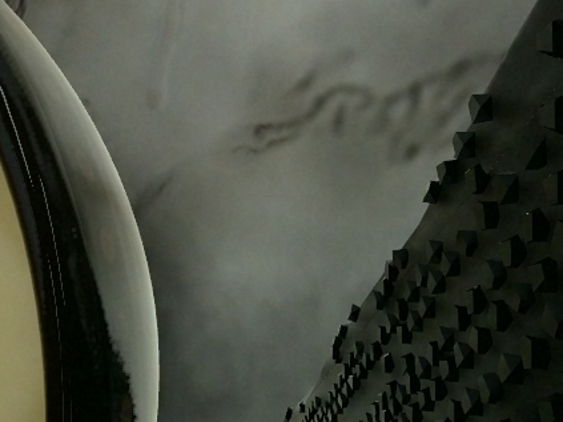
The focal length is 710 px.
1. Measure how far the spot at <220, 322> is from the gripper's fingertips.
A. 0.027 metres B. 0.044 metres
B
2. Would the tool's pointing direction hit within 0.03 metres of the spot at <128, 139>?
A. No B. Yes
B
3. How far are you from the spot at <156, 187>? Measure from the fingertips.
A. 0.051 metres B. 0.095 metres
A
4. Estimate the distance between the camera and the spot at <128, 139>.
A. 0.117 metres B. 0.242 metres C. 0.056 metres D. 0.027 metres
A
